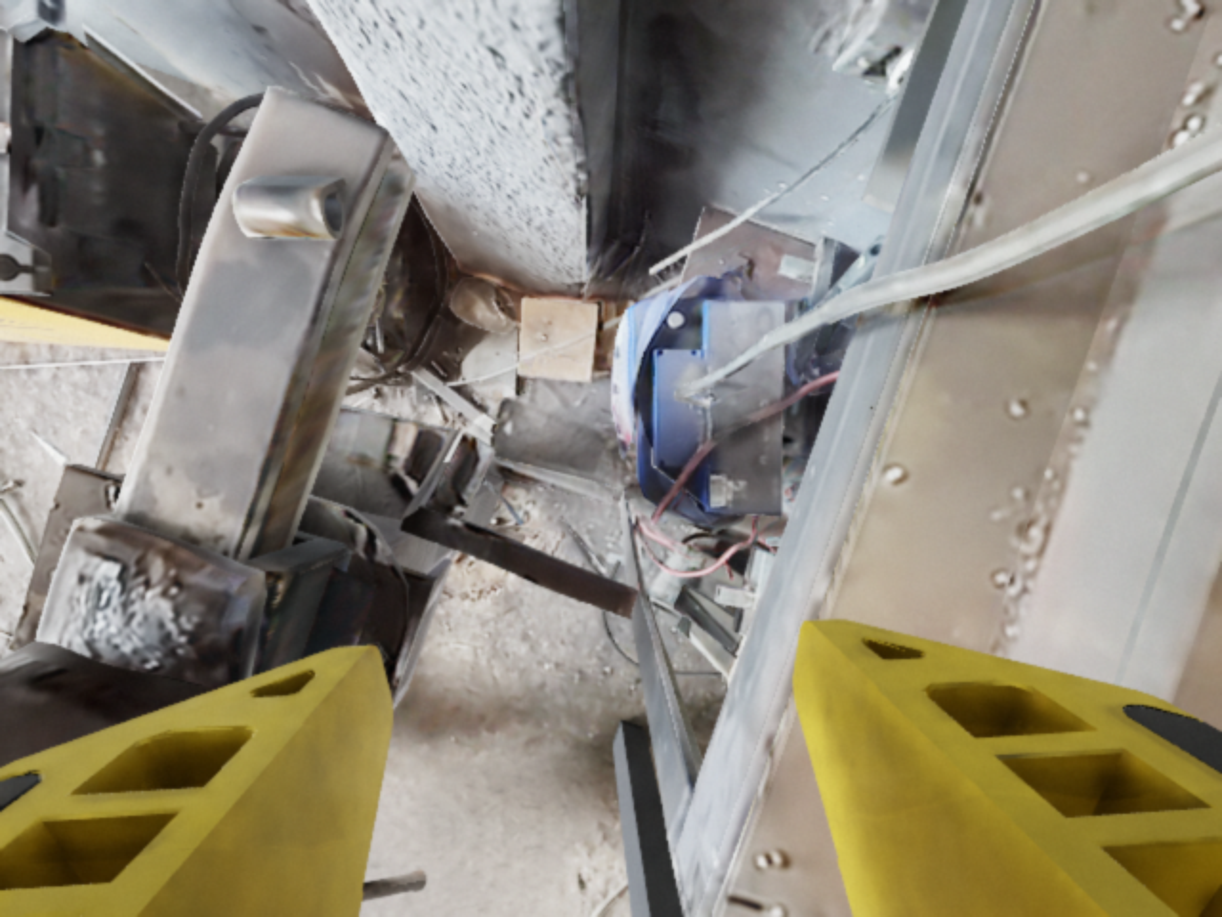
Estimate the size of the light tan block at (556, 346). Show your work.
Actual size: about 11.8 cm
Edge pixels: (553, 380), (560, 302)
Apparent size = sqrt((560 - 553)^2 + (380 - 302)^2) = 78 px
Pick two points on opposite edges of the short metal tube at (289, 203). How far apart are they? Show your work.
Actual size: about 2.5 cm
Edge pixels: (289, 175), (289, 238)
Apparent size = 238 - 175 = 63 px
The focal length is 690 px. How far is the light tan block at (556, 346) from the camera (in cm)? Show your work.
Distance from the camera = focal length * actual size / apparent size = 690 * 11.8 / 78 = 104.4 cm
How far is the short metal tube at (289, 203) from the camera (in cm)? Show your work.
Distance from the camera = focal length * actual size / apparent size = 690 * 2.5 / 63 = 27.4 cm
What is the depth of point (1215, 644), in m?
0.13
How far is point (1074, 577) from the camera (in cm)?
15.2
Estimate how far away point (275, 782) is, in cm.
6.2
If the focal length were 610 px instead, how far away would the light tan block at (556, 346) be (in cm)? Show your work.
Distance from the camera = focal length * actual size / apparent size = 610 * 11.8 / 78 = 92.3 cm
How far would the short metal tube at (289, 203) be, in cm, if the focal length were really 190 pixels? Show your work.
Distance from the camera = focal length * actual size / apparent size = 190 * 2.5 / 63 = 7.5 cm
